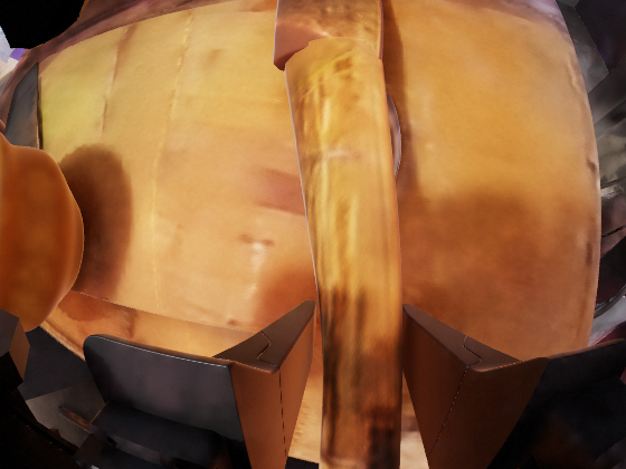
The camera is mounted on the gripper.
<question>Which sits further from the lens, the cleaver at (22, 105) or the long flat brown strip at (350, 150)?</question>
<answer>cleaver</answer>
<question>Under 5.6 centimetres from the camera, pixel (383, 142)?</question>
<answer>No</answer>
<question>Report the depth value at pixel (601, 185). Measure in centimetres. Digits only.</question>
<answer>28.1</answer>
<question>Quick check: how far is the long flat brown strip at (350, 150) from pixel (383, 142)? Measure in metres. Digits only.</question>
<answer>0.016</answer>
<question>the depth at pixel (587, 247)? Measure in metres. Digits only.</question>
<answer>0.146</answer>
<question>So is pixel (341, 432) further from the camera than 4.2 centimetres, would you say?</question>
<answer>Yes</answer>
